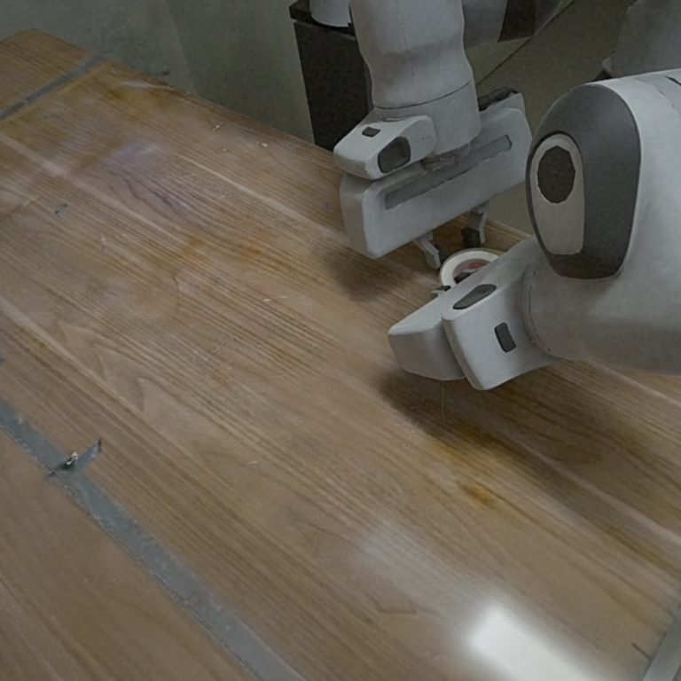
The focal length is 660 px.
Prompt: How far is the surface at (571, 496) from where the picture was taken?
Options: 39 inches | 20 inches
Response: 20 inches

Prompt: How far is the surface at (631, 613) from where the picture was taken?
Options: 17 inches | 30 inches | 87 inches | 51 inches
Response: 17 inches

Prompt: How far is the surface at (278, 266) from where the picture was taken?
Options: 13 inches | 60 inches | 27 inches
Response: 27 inches

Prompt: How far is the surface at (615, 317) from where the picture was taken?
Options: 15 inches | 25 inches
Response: 15 inches

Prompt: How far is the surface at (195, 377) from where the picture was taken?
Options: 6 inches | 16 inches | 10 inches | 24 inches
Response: 24 inches

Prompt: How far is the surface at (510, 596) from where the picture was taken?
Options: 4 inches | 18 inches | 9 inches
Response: 18 inches

